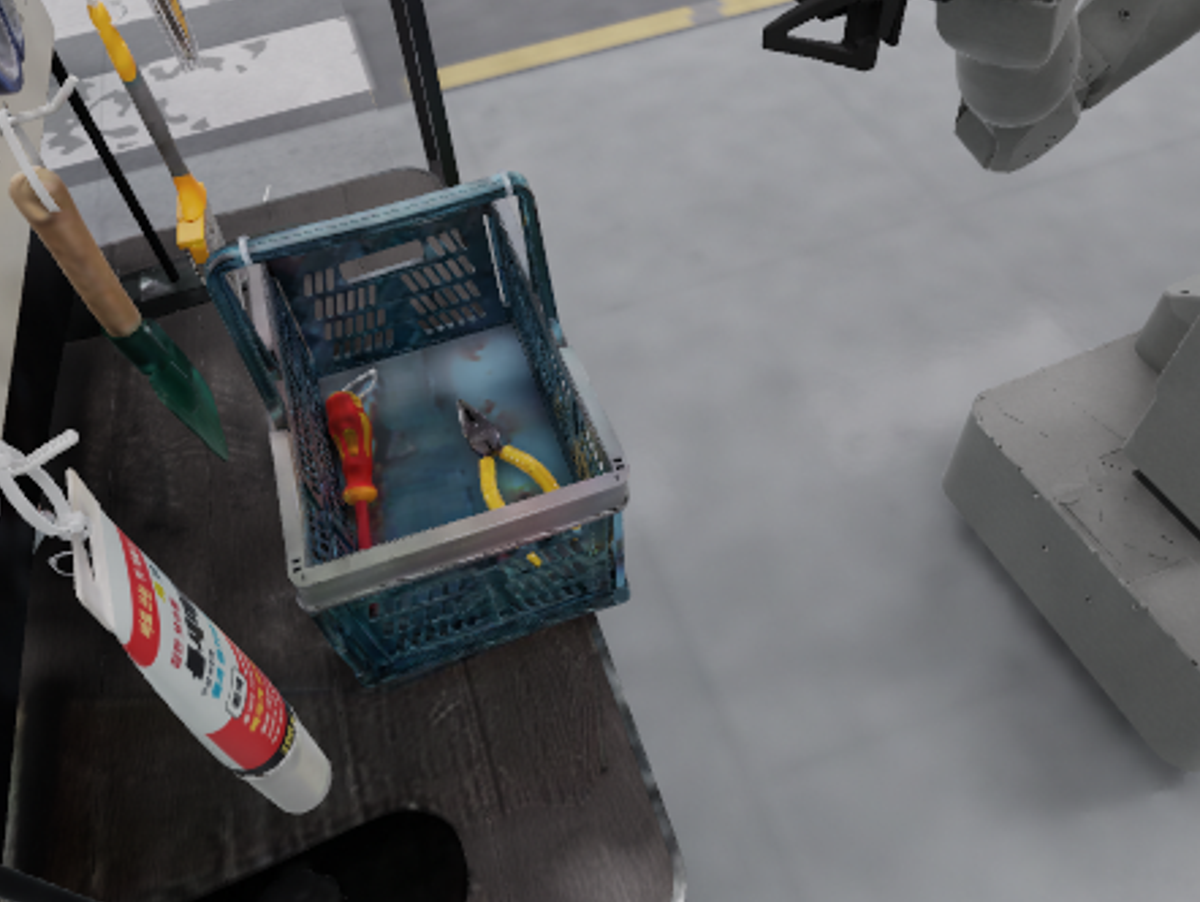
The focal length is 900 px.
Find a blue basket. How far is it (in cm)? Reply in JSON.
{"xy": [427, 517], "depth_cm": 68.0}
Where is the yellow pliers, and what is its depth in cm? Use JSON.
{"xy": [484, 433], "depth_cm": 71.1}
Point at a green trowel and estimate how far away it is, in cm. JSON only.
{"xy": [47, 213], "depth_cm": 36.8}
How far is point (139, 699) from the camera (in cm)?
61.1
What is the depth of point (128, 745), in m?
0.591
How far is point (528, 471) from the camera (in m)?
0.686
